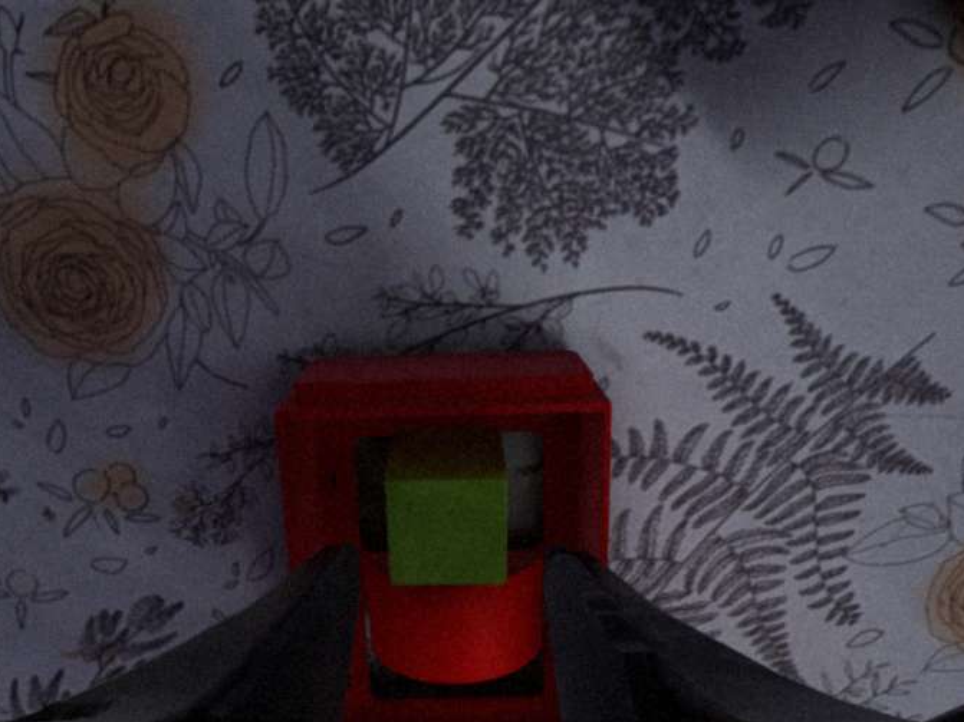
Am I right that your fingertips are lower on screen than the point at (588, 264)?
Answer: yes
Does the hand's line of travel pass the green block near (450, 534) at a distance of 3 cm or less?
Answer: yes
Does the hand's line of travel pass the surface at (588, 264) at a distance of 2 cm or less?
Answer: no
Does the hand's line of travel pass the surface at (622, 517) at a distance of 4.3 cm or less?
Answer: no
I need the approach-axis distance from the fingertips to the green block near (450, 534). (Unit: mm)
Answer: 12
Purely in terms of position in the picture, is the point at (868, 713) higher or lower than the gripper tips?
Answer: lower
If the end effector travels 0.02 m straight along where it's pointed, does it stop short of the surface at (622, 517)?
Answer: yes
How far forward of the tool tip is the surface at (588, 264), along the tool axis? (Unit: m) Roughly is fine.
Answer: 0.06
